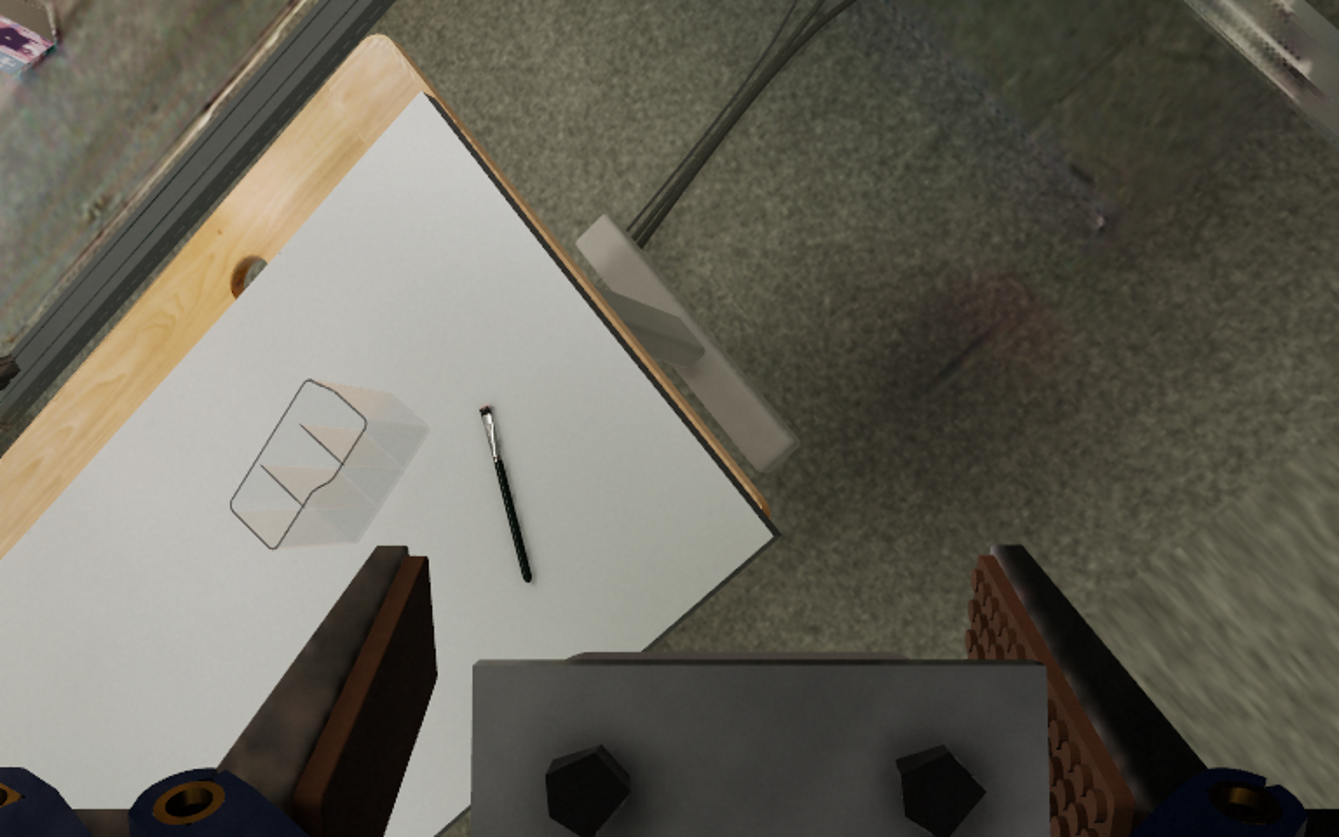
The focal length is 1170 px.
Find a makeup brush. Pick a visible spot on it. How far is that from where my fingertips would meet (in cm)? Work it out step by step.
Where the fingertips would meet: at (697, 574), depth ≈ 17.8 cm
Makeup brush: at (489, 426), depth ≈ 95.4 cm
Ahead = object depth - fingertip depth = 95.4 - 17.8 = 77.6 cm
Right of the fingertips ≈ -15.2 cm
Down from the fingertips ≈ -1.7 cm
Total distance = sqrt(ahead^2 + right^2 + down^2) = sqrt(77.6^2 + (-15.2)^2 + (-1.7)^2) = 79.1 cm
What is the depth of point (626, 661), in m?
0.056
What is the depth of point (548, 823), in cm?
5.4
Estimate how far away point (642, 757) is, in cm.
5.5
